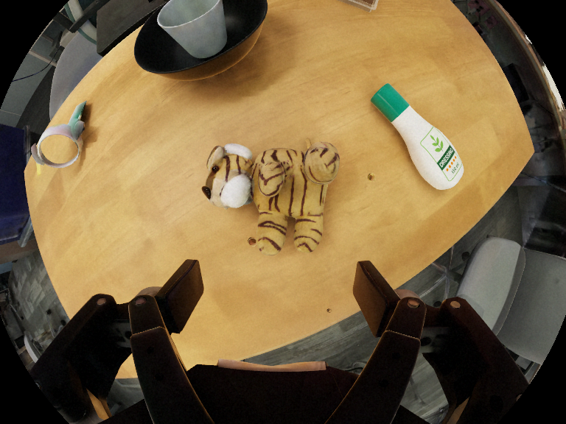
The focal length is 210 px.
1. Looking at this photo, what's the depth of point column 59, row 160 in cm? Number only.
22.6
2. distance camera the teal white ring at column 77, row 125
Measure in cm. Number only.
19.2
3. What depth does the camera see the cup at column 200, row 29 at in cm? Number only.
14.9
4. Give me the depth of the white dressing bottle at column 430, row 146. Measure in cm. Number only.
18.6
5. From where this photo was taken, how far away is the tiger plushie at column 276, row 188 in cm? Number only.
14.2
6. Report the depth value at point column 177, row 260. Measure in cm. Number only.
23.9
